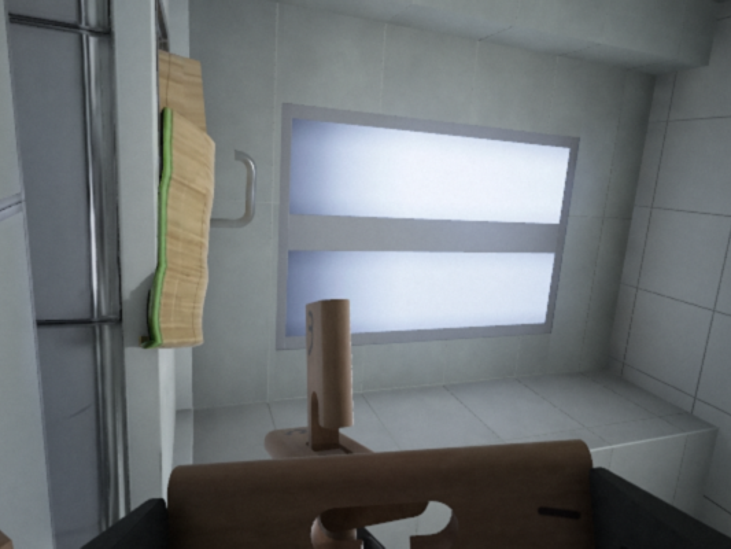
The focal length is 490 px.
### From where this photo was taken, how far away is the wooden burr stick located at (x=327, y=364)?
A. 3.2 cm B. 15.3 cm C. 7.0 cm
B

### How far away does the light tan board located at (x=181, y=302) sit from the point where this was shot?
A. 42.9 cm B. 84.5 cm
B

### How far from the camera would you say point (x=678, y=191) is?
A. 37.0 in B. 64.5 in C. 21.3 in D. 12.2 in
B

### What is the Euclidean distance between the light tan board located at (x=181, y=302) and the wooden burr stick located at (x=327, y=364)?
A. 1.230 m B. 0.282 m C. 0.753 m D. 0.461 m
C

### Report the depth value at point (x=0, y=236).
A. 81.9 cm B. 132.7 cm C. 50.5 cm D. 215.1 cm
C

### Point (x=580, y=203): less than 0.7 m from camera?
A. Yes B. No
B

